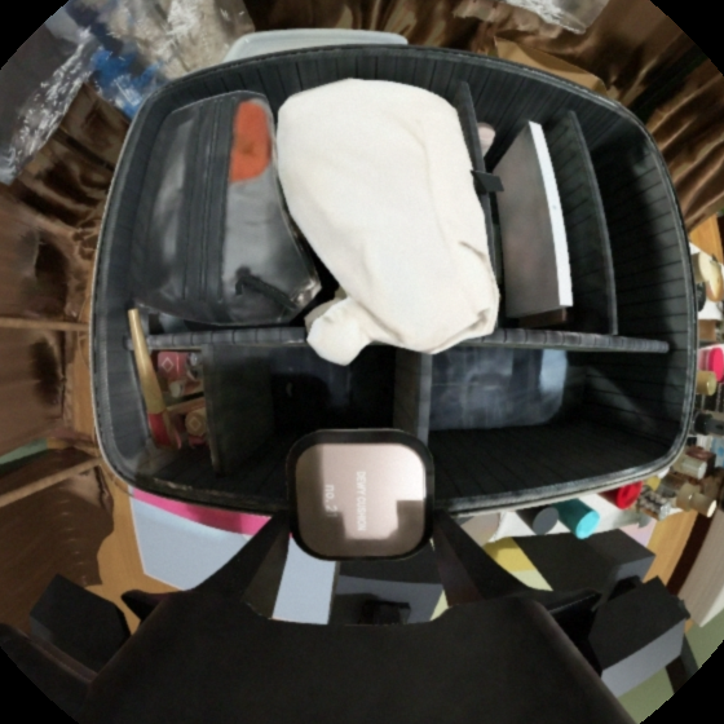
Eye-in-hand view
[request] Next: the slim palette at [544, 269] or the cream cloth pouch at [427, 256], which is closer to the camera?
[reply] cream cloth pouch
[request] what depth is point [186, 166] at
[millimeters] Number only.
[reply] 161
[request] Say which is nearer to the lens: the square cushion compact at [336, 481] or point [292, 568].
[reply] square cushion compact at [336, 481]
